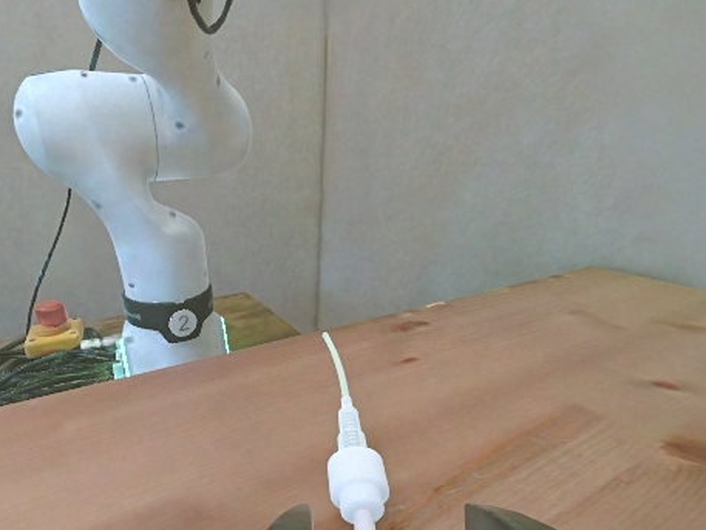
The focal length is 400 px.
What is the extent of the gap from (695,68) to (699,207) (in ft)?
0.519

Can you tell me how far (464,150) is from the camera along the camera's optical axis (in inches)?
32.50

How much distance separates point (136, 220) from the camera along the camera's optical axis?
427 mm

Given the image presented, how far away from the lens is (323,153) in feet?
3.810

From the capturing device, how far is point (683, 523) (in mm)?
200

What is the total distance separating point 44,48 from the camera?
0.728 m

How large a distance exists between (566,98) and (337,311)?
71.9 cm

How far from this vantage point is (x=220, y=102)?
0.439 m

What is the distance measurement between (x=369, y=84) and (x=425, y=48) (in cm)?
16.1

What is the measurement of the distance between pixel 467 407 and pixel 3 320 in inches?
37.36

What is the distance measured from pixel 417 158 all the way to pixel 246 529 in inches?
32.78

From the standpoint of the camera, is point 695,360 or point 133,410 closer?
point 133,410

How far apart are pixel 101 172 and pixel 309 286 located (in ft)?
2.827

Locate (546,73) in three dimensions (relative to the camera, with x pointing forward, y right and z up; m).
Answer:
(0.708, 0.266, 0.270)

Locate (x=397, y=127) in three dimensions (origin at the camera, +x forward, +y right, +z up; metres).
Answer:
(0.945, 0.072, 0.279)

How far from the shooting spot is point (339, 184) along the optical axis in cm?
112.4

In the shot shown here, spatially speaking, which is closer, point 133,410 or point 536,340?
point 133,410

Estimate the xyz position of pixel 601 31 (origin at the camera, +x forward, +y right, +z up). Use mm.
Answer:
(651, 308, 293)

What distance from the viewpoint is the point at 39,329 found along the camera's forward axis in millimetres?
525

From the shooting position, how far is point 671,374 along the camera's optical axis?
1.125ft
